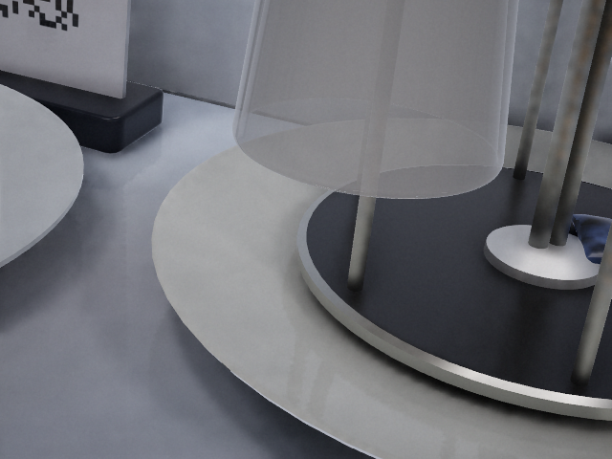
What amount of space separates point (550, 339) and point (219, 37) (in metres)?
0.289

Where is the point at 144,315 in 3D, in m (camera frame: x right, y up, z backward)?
(-0.056, -0.030, -0.345)

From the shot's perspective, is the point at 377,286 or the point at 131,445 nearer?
the point at 131,445

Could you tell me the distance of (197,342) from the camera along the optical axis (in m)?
0.333

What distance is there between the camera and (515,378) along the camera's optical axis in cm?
28.7

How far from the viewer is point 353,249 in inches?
12.53

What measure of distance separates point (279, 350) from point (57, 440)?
6.7 cm

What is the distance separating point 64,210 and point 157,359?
7.4cm

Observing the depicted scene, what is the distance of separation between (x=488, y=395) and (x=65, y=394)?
4.92 inches

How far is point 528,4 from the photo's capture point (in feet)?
1.531

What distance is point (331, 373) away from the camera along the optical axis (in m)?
0.289

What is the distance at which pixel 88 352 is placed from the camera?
32.1 centimetres

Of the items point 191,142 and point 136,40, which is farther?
point 136,40

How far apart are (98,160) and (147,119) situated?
0.131ft

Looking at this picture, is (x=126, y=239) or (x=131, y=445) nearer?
(x=131, y=445)

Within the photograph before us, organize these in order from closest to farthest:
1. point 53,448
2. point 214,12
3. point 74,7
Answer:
point 53,448
point 74,7
point 214,12

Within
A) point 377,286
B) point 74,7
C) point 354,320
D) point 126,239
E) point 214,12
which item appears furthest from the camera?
point 214,12

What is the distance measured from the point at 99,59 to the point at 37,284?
15.7 centimetres

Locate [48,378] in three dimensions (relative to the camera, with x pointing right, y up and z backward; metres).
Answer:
(-0.079, -0.046, -0.306)

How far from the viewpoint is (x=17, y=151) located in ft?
1.391

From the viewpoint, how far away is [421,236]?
0.365 metres

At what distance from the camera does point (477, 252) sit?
358mm

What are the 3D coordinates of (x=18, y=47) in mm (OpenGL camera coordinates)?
(-141, 89, -490)
